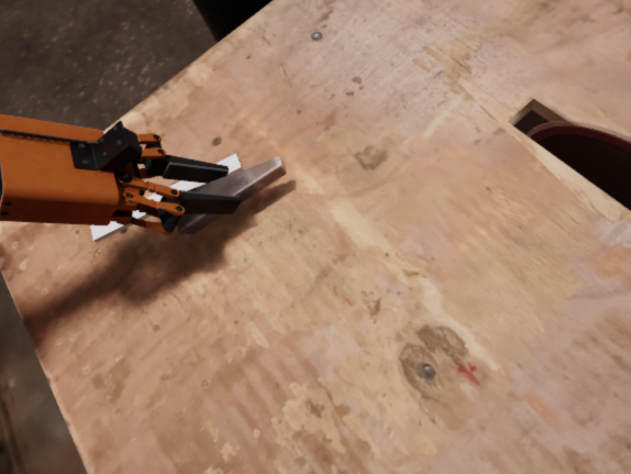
- In three-dimensional space, how far apart are the spot at pixel (x=618, y=168) and the spot at pixel (x=246, y=8)? Give it in centimetres.
= 57.0
- Give me the range from the camera to the dark wedge seen at (x=240, y=182). Give it in centimetres.
= 53.2
- Out of the spot at pixel (x=618, y=168) and the spot at pixel (x=33, y=201), which is closer in?
= spot at pixel (x=33, y=201)
- Quick one: depth of the spot at pixel (x=51, y=162)? Give it in centimetres.
= 41.4
- Going by depth from the camera, is the spot at pixel (x=246, y=8) the nearer one relative to the spot at pixel (x=97, y=208)? True or false?
= false
